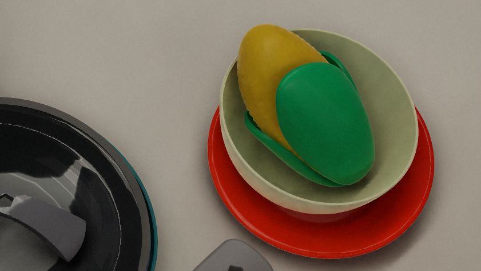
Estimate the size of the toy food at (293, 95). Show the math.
Real size ~ 7.2 cm
Edge pixels: (239, 48), (372, 164)
Size in the image = sqrt((372 - 239)**2 + (164 - 48)**2) = 176 px
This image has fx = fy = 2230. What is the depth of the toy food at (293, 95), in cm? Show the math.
Depth = focal length * real size / size in the image = 2230 * 7.2 / 176 = 91.2 cm
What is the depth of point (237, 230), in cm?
89.3
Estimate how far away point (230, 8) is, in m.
0.950
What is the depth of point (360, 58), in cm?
90.7
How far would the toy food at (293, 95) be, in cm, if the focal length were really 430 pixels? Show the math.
Depth = focal length * real size / size in the image = 430 * 7.2 / 176 = 17.6 cm
